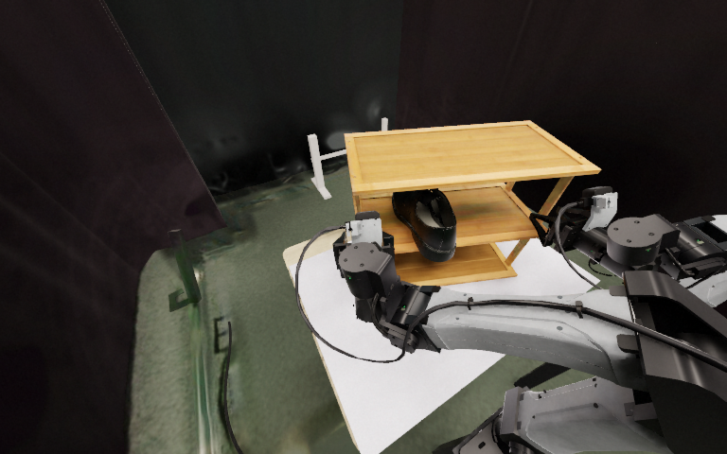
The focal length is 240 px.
Seen from the camera, the surface at (529, 445) lies at a depth of 338 mm.
Of the surface at (531, 410) and the black leather shoe at (436, 217), the more distant from the viewpoint is the black leather shoe at (436, 217).
Relative to the camera, the surface at (367, 421) sits at a depth of 482 mm.
Taking depth into account, the surface at (531, 410) and the black leather shoe at (436, 217) are 380 mm apart.
Of the two, the surface at (516, 130) and the surface at (464, 452), the farther is the surface at (516, 130).
The z-distance from the camera to the surface at (556, 188) is 533 mm.
